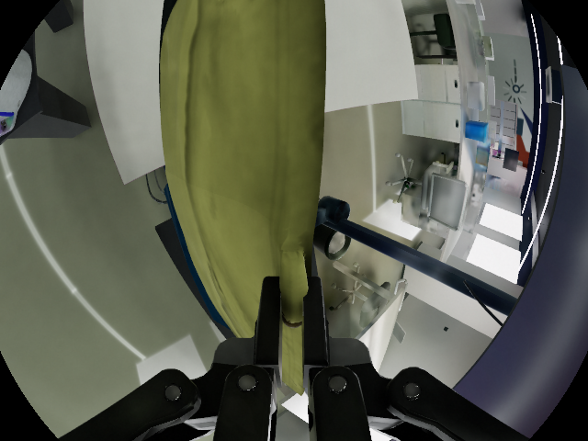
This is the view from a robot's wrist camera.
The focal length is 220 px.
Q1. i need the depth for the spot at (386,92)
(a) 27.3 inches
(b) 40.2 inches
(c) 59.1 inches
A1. (a)

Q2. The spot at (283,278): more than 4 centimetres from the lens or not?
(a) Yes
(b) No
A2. (a)

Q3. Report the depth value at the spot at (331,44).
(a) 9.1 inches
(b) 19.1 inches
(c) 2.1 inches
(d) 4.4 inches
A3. (b)

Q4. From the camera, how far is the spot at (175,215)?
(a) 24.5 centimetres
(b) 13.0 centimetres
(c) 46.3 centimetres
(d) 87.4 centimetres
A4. (a)

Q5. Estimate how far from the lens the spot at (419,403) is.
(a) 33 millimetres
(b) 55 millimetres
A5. (a)

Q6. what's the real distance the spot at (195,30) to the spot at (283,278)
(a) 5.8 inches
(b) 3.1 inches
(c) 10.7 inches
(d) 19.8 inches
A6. (a)

